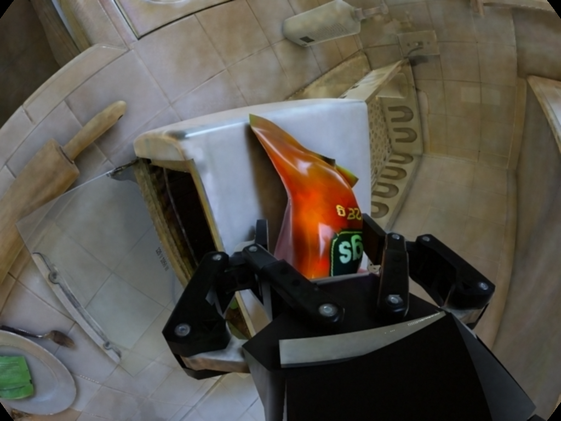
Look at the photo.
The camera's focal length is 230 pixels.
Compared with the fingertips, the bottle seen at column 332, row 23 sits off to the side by 3in right.
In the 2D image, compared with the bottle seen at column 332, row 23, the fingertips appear lower.
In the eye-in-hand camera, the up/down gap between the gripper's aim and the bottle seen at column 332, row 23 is 10in up.
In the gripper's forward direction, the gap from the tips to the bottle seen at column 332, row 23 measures 9in.
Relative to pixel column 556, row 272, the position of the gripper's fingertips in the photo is higher.
